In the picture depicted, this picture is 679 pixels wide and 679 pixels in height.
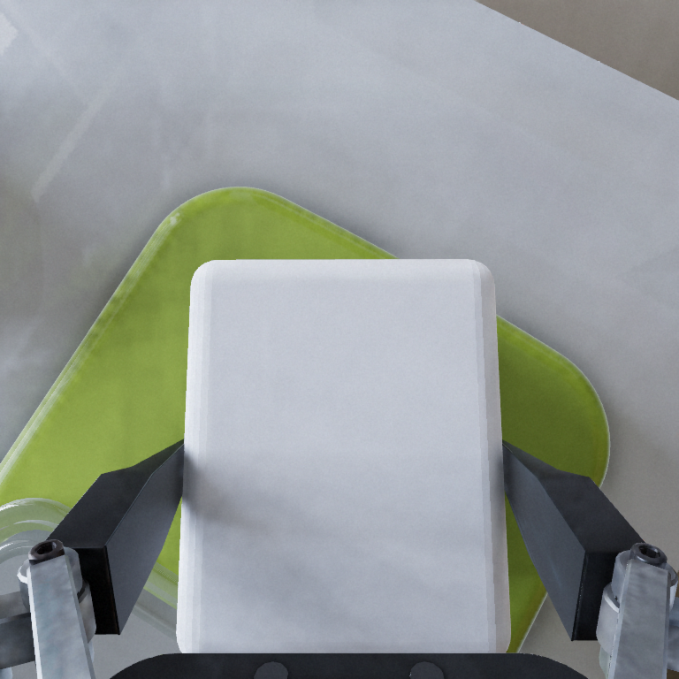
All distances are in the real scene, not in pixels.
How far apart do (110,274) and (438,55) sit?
20.5 centimetres

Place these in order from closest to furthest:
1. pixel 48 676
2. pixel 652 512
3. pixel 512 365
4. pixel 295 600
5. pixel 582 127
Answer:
pixel 48 676
pixel 295 600
pixel 512 365
pixel 652 512
pixel 582 127

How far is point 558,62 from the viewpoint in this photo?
0.883 feet

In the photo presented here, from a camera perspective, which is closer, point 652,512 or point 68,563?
point 68,563

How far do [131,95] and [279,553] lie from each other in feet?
0.808

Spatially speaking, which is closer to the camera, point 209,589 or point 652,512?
point 209,589

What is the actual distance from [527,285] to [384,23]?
0.160 metres

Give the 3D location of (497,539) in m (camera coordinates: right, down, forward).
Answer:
(0.042, 0.053, 0.134)

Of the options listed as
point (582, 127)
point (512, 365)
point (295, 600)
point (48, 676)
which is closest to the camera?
point (48, 676)

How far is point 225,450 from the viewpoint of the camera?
0.449ft

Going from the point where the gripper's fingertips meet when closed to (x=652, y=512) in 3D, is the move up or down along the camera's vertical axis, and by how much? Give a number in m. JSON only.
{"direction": "down", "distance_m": 0.051}

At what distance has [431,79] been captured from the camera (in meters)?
0.268

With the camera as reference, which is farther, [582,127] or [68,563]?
[582,127]

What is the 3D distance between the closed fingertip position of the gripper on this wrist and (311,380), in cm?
2.9

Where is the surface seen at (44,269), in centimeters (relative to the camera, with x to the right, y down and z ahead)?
(-14.7, -3.5, 25.4)

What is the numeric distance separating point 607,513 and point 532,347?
123 mm

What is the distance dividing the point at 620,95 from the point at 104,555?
30.7 cm

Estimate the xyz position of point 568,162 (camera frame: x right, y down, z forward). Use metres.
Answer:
(0.117, -0.091, 0.261)

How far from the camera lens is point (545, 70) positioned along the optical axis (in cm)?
26.8

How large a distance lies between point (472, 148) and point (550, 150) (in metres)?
0.040

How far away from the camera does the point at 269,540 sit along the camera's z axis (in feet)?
0.438

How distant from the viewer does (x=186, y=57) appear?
27.0 cm

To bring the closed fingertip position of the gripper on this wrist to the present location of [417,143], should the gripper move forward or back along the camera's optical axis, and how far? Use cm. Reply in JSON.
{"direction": "forward", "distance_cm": 10.2}

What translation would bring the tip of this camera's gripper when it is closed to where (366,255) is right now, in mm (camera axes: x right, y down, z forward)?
(11, -66, 63)

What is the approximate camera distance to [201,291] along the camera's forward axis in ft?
0.472

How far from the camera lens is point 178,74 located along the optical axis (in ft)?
0.881

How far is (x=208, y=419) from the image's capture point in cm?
13.8
